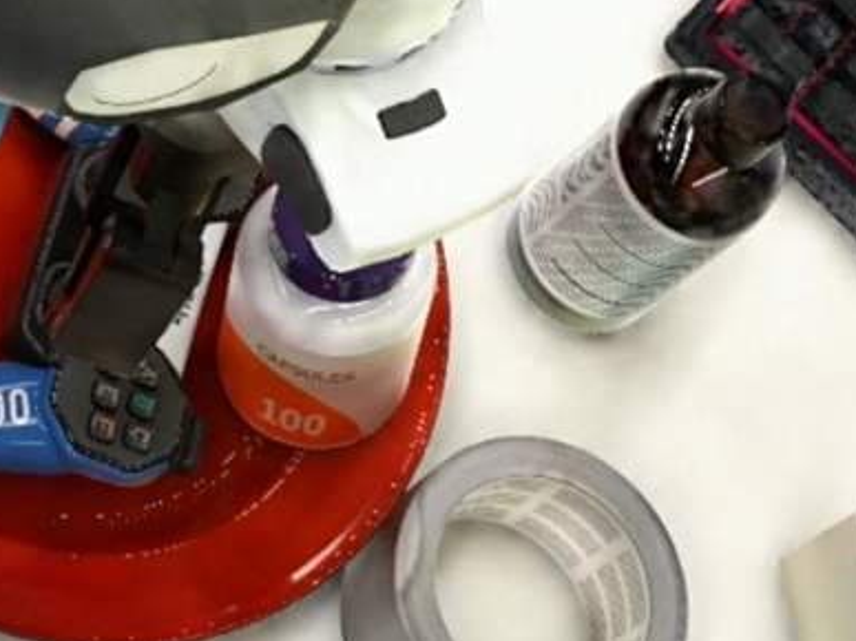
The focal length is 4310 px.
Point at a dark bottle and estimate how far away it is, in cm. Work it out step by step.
Location: (622, 224)
Edge pixels: (584, 137), (698, 269)
Span in pixels = sqrt((698 - 584)**2 + (269 - 137)**2) = 174 px
Actual span ~ 5.8 cm
Distance = focal length * actual span / span in pixels = 4310 * 5.8 / 174 = 143.7 cm
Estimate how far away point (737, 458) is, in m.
1.483
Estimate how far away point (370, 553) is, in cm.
138.8
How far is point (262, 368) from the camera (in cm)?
136.6
